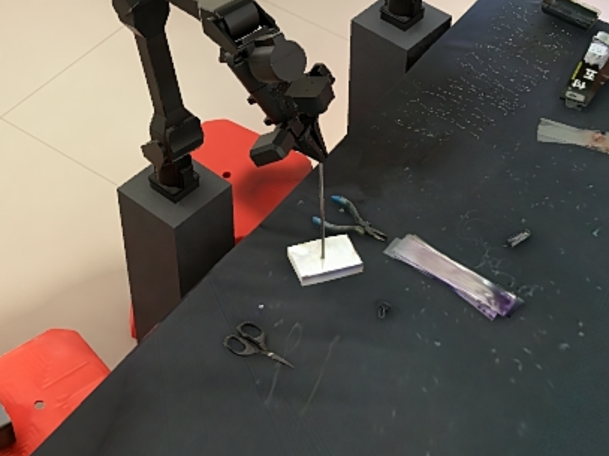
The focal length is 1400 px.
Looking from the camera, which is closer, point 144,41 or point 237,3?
point 237,3

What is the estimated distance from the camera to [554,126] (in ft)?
8.211

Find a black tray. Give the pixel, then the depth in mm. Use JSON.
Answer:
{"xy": [573, 14], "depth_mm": 2718}

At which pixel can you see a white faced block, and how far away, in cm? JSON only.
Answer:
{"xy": [301, 257], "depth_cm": 221.2}

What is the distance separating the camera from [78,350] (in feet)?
8.319

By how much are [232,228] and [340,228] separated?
0.250 m

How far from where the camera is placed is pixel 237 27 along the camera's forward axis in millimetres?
1933

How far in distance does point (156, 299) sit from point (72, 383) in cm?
21.0

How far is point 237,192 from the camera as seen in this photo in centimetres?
281.4

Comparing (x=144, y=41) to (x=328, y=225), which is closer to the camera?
(x=144, y=41)

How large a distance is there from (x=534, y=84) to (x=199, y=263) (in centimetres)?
70.2

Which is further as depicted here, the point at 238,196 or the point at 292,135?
the point at 238,196

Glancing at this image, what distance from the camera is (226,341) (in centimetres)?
215.8

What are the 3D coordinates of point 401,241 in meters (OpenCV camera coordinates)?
(0.160, 0.022, 2.306)

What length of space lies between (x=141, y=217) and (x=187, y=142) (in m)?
0.193

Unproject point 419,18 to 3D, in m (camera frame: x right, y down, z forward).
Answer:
(0.223, -0.406, 2.708)

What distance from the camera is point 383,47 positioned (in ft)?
8.833

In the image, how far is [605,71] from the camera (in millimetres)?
2570

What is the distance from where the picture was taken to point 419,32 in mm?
2688
